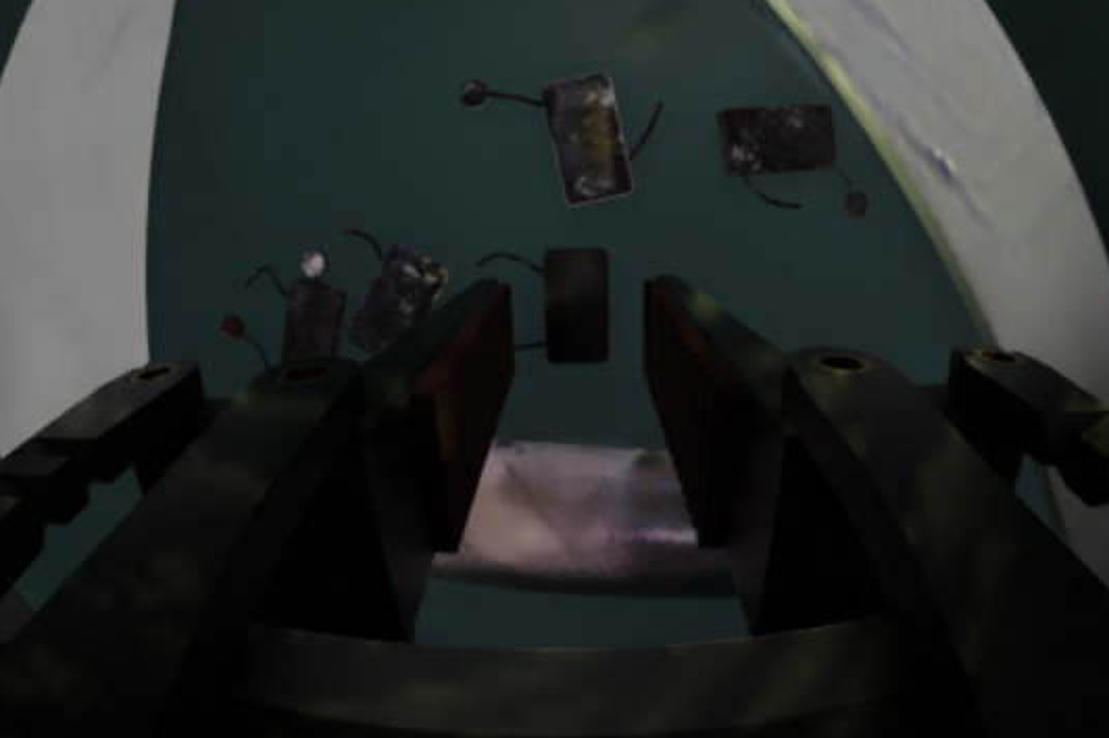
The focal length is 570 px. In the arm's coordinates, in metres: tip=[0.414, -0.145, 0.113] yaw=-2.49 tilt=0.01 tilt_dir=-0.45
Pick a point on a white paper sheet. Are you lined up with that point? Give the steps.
White paper sheet: pixel (17, 330)
Spot straight below the gripper: (578, 312)
Gap right in the image ≈ -0.226 m
Gap up in the image ≈ 0.002 m
Image right, in the arm's axes = (cos(yaw), sin(yaw)) = (cos(-2.49), sin(-2.49)) = (-0.795, -0.606)
Image up, in the arm's axes = (-sin(yaw), cos(yaw)) = (0.606, -0.795)
Move = gap right · image right + gap up · image up = -0.226 · (-0.795, -0.606) + 0.002 · (0.606, -0.795) = (0.181, 0.135) m
Goal = tip + move = (0.414, -0.145) + (0.181, 0.135) = (0.595, -0.010) m
Distance to move = √(0.181² + 0.135²) = 0.226 m
Lined up (within 0.02 m)? 0.226 ≥ 0.02, so no
